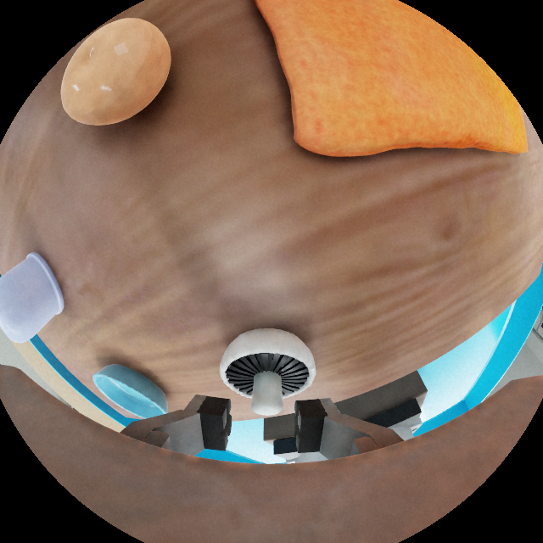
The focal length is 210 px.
The sideways correction needed to align the end effector with the point at [104, 322] is 10 cm left.
Lining the jaws up with the point at [383, 318] requires a translation of 6 cm right and 4 cm up.
Relative to the gripper, the light blue round bowl seen at [127, 385] is on the left.
Looking down the gripper's axis, the fingertips are behind the light blue round bowl seen at [127, 385] by 3 cm.
Straight-line range from the fingertips to the point at [288, 381]: 2 cm.
To line the gripper up with the point at [104, 322] in its own frame, it must move 3 cm up.
